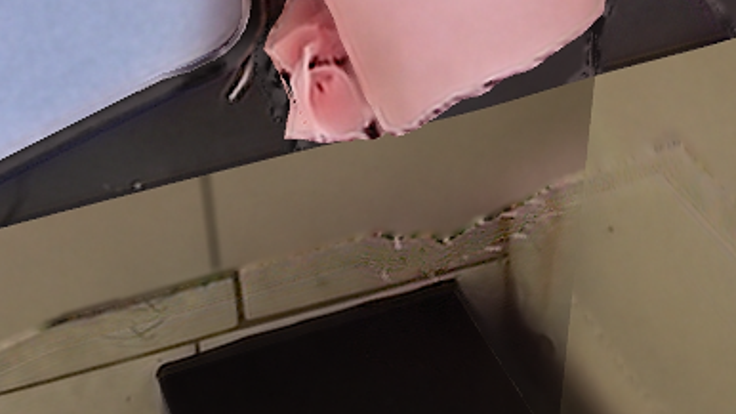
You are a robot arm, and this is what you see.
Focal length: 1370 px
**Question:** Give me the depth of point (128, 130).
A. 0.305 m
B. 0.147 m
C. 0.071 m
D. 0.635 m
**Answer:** A. 0.305 m

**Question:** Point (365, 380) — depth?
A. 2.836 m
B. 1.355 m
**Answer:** B. 1.355 m

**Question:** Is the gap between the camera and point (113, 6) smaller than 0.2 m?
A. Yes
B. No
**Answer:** B. No

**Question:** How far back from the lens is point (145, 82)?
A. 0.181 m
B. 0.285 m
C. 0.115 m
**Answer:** B. 0.285 m

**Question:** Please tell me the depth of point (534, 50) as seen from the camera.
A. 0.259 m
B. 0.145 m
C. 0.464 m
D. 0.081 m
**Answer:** A. 0.259 m

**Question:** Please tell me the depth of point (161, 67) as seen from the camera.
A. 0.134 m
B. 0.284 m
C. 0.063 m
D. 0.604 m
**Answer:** B. 0.284 m

